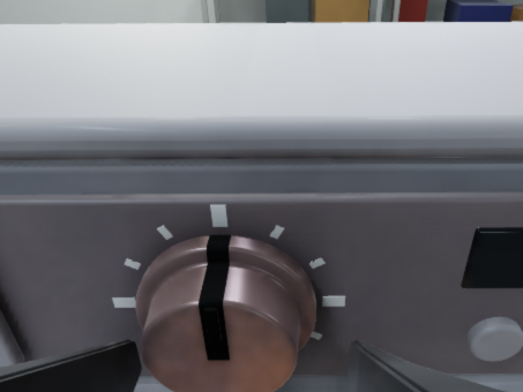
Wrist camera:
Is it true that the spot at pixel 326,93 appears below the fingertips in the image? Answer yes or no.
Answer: No.
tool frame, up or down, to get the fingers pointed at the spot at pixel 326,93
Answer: Up.
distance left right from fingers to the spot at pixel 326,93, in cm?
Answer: Right 2.3 cm.
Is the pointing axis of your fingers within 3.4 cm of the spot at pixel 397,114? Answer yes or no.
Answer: No.
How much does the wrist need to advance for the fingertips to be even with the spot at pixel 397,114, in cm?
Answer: Approx. 1.2 cm.
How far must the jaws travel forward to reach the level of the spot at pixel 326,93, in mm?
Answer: Approx. 28 mm.
